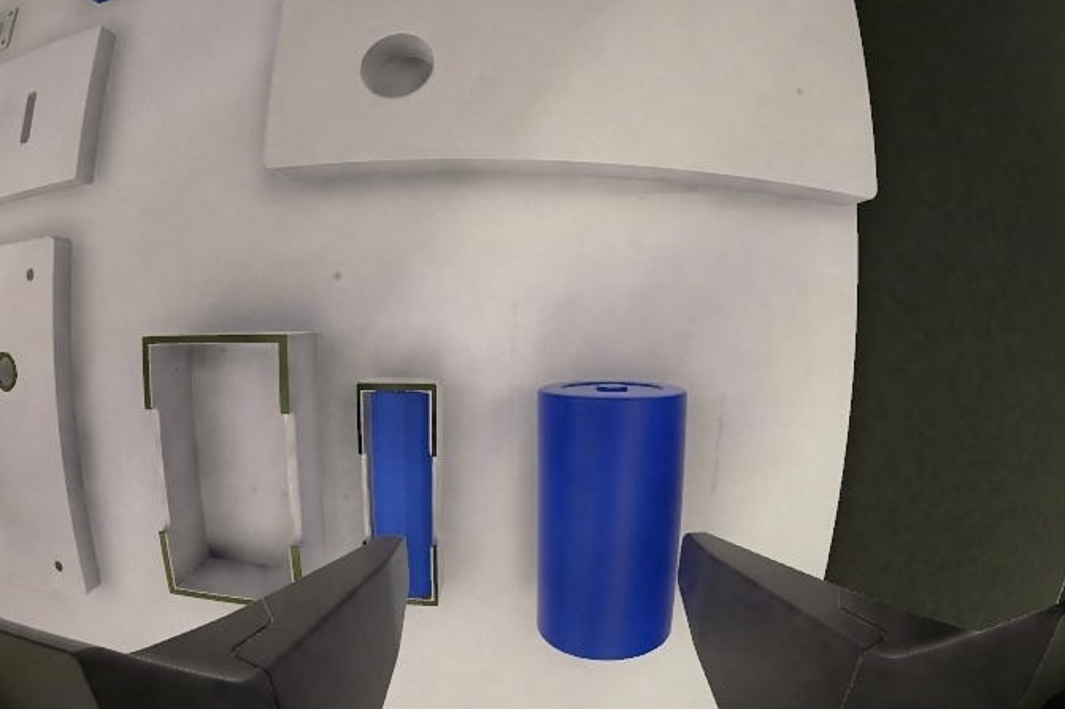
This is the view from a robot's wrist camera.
**Not the length, the width: how wide is the large blue cylinder near (615, 435)? Give it in cm. Number only.**
3.1

**Estimate depth: the thin blue cylinder near (410, 417). Give it in cm. Number only.**
12.4

